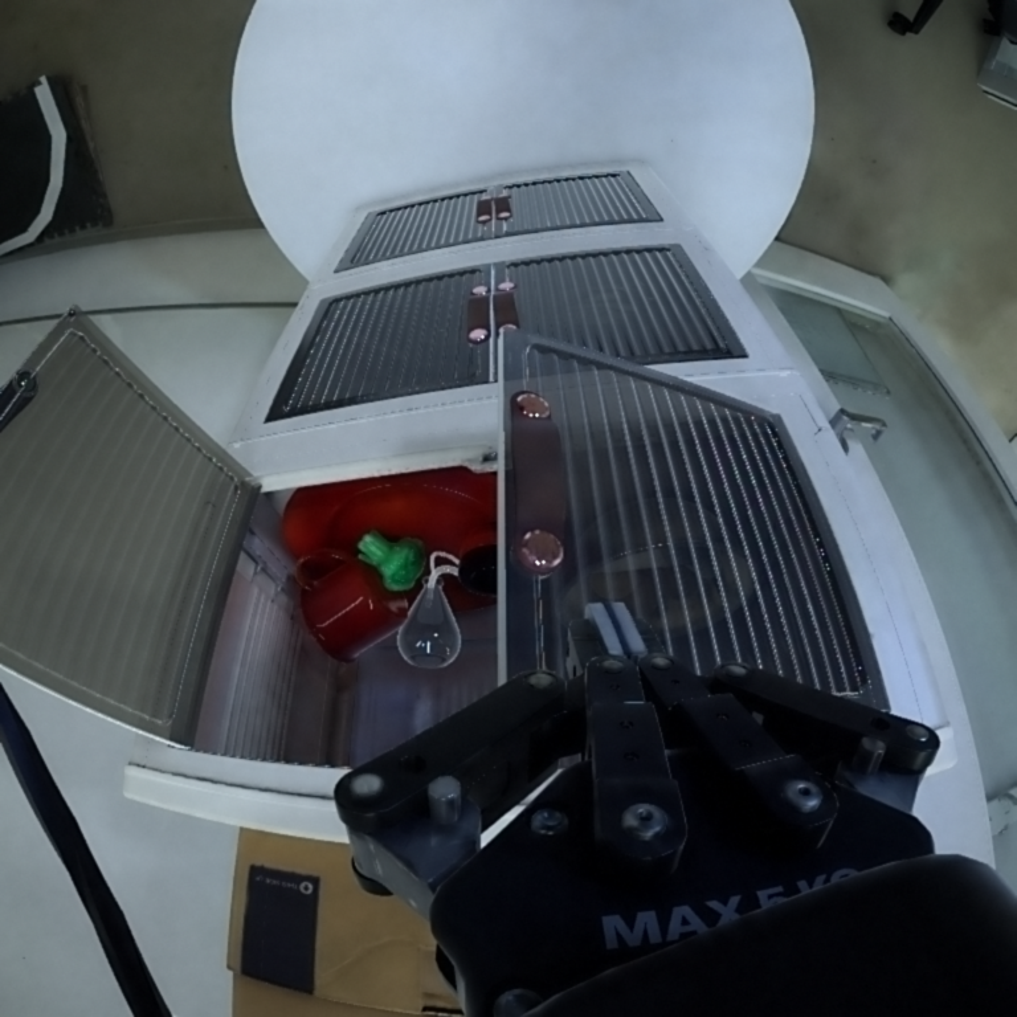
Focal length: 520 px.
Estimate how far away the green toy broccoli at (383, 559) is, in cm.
48.0
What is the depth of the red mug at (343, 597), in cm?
47.4
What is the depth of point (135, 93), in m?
0.913
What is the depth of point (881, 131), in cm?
103.0
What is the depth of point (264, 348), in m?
0.930
